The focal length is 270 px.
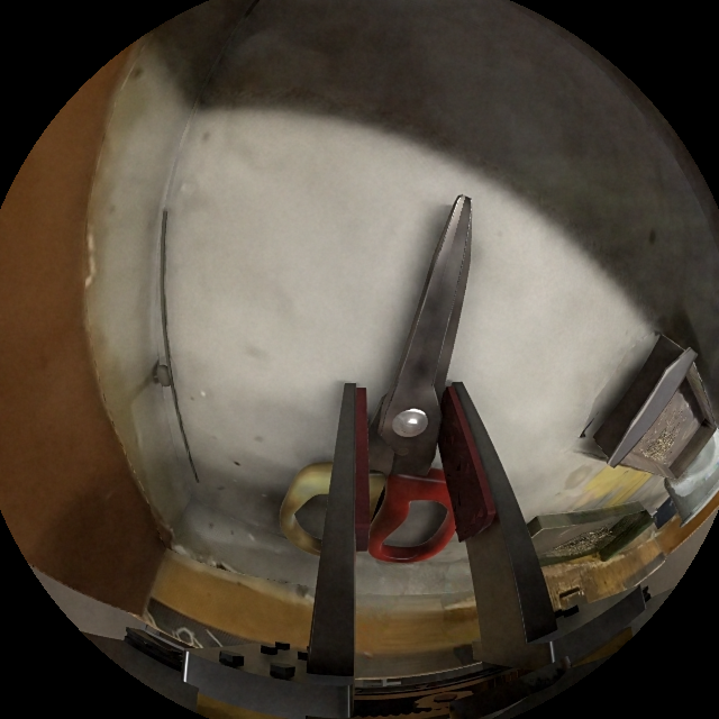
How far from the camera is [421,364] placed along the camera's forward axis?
71 millimetres

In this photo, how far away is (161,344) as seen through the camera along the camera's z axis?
8.3 cm

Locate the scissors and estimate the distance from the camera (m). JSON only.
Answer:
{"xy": [415, 417], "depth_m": 0.078}

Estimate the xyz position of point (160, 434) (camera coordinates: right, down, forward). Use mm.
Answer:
(-91, 34, 96)

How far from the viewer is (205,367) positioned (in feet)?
0.283

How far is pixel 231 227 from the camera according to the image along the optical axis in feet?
0.210

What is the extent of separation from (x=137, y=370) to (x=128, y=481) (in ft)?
0.165

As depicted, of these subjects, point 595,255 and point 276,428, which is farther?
point 276,428

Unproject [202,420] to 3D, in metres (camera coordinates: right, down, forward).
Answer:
(-0.067, 0.026, 0.099)

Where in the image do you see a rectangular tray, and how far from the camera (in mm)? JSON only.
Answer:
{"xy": [644, 408], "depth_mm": 62}

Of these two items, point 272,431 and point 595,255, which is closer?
point 595,255

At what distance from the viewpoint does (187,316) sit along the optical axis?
0.077 m

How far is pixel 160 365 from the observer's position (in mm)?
84

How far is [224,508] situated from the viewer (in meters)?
0.136

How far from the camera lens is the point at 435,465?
0.104 meters

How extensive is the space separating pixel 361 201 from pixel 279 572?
0.192 metres

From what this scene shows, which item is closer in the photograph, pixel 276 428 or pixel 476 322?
pixel 476 322

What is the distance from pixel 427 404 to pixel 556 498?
0.139 metres

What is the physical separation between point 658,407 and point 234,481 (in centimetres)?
20.5

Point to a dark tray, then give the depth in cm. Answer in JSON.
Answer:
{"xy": [564, 524], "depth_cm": 12.5}
